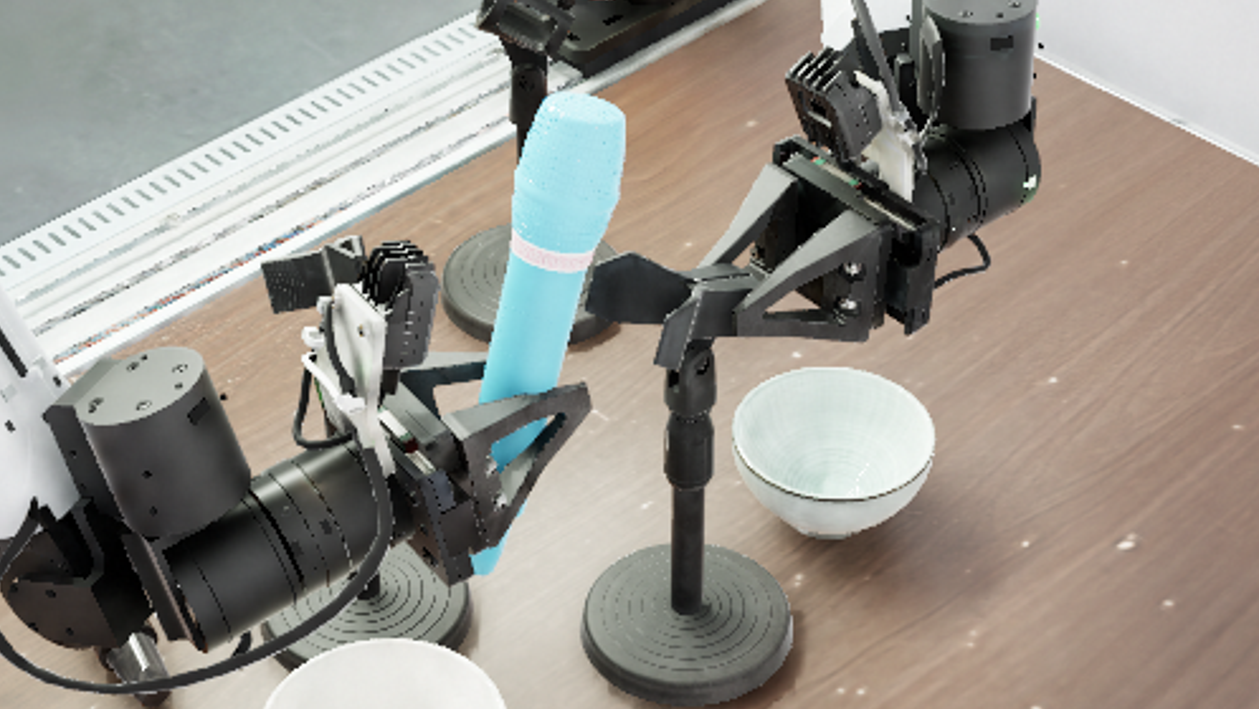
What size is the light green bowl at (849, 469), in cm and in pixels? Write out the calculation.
Physical size ≈ 10.6 cm
Edges: (735, 453), (934, 453)
Size in pixels = 934 - 735 = 199 px
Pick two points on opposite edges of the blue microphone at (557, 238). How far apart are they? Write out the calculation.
Physical size ≈ 13.6 cm
Edges: (533, 391), (580, 94)
Size in pixels = sqrt((580 - 533)^2 + (391 - 94)^2) = 301 px
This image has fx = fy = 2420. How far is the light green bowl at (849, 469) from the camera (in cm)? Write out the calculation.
Distance from the camera = focal length * physical size / size in pixels = 2420 * 10.6 / 199 = 128.9 cm
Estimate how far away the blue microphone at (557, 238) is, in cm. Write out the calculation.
Distance from the camera = focal length * physical size / size in pixels = 2420 * 13.6 / 301 = 109.3 cm
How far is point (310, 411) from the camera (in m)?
1.404
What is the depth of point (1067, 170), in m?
1.602
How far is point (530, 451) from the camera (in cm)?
109.4
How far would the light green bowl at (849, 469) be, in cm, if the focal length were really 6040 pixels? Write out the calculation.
Distance from the camera = focal length * physical size / size in pixels = 6040 * 10.6 / 199 = 321.7 cm
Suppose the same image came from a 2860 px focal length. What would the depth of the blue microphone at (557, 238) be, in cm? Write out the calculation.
Distance from the camera = focal length * physical size / size in pixels = 2860 * 13.6 / 301 = 129.2 cm
